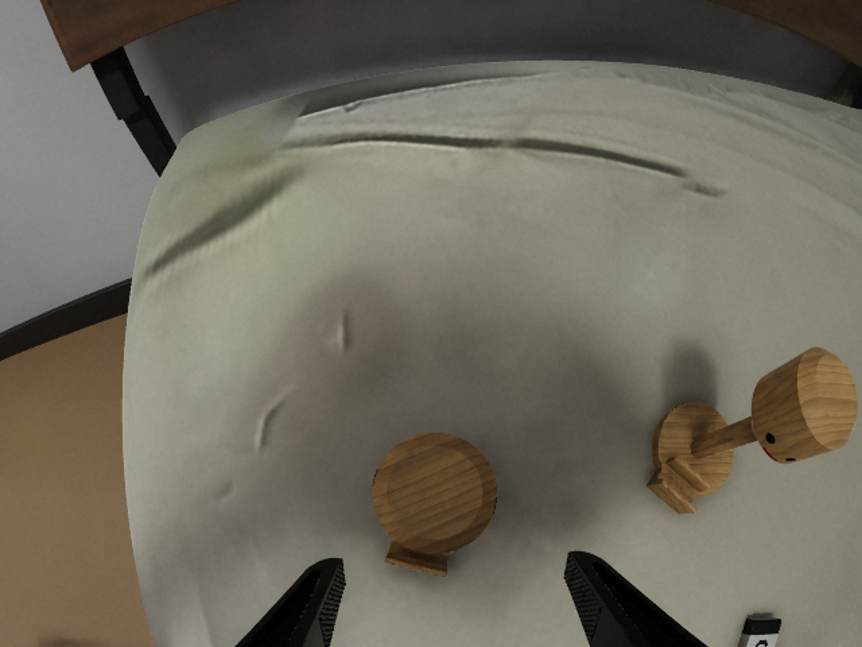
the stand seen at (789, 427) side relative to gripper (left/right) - right
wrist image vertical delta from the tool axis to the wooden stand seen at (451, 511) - up by 1.1 cm
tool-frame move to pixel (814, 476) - right by 23.8 cm, down by 3.7 cm, forward by 7.1 cm
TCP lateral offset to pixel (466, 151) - right by 1.9 cm
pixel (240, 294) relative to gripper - left by 11.9 cm, up by 7.4 cm, forward by 13.4 cm
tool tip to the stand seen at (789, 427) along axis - 0.6 cm
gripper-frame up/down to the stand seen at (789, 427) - up by 3.0 cm
